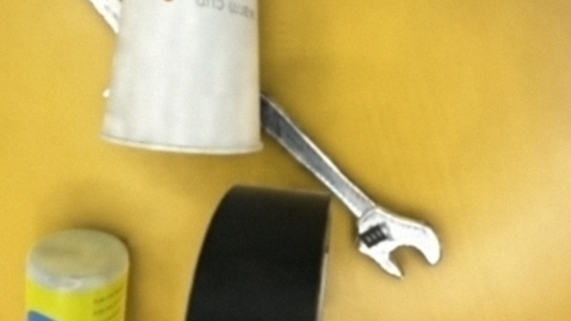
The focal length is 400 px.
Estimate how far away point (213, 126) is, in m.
0.178
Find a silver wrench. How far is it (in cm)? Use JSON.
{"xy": [372, 218], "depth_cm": 23.1}
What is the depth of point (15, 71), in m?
0.282
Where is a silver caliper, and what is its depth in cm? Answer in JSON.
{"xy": [105, 0], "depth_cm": 24.3}
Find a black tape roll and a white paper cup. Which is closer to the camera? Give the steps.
Black tape roll: pixel (262, 318), depth ≈ 14.6 cm
White paper cup: pixel (197, 95), depth ≈ 17.4 cm
Depths: 14.6 < 17.4
Answer: black tape roll
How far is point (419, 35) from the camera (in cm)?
20.7
